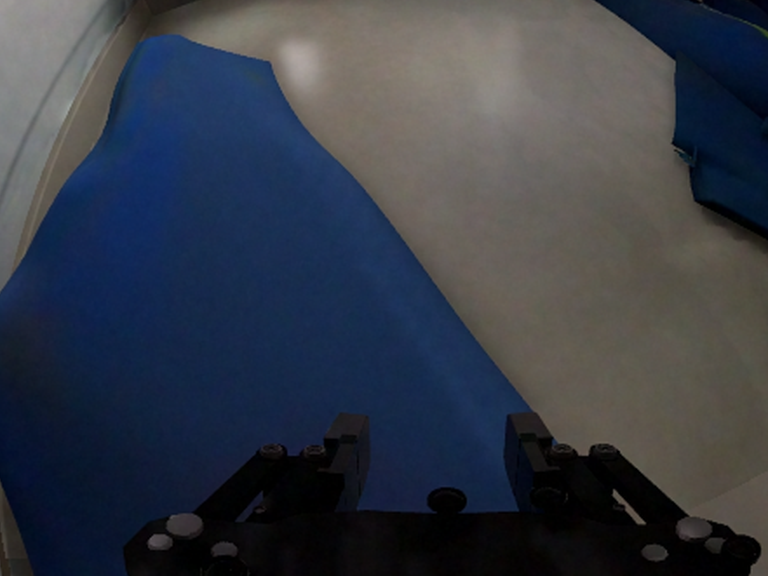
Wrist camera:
Q: Left or right of the gripper: the spot at [523, 399]?
A: Right.
Q: For the next grasp on the blue work jacket at [763, 164], shift left or shift right?
A: Right.
Q: how much left or right till im lined up with the spot at [103, 371]
A: 6.7 in to the left.
Q: Measure how far the blue work jacket at [763, 164] sits above or below the gripper's centerline in the wrist view.
A: 5.3 in up.
Q: I need the approach-axis distance from the fingertips to the blue work jacket at [763, 164].
A: Around 7.9 in.
